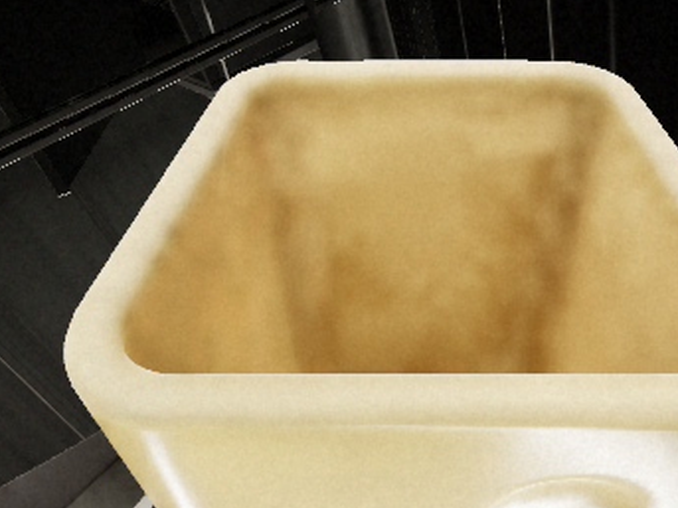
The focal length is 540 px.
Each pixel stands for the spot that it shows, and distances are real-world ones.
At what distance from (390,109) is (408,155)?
1.2 centimetres

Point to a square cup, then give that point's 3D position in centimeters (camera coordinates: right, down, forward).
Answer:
(520, 425), at (1.7, 1.6, 4.9)

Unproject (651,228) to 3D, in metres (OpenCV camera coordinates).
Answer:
(0.051, -0.004, 0.081)

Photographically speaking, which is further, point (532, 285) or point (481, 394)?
point (532, 285)

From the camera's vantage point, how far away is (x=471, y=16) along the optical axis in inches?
60.14

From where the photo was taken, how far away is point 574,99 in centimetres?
10.4

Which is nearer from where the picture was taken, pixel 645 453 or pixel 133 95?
pixel 645 453

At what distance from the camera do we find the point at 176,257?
81 millimetres

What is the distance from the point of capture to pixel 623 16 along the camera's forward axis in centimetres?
116.7

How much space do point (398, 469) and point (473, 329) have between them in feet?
0.348

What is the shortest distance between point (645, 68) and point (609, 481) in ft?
4.855

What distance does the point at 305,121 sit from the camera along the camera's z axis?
0.385 ft

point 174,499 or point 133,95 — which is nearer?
point 174,499

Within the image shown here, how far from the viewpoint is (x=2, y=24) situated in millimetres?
1131

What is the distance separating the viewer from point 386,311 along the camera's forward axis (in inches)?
6.07

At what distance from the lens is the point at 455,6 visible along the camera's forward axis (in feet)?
5.154

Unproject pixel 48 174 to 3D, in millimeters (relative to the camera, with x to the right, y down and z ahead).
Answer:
(-523, -156, 1082)
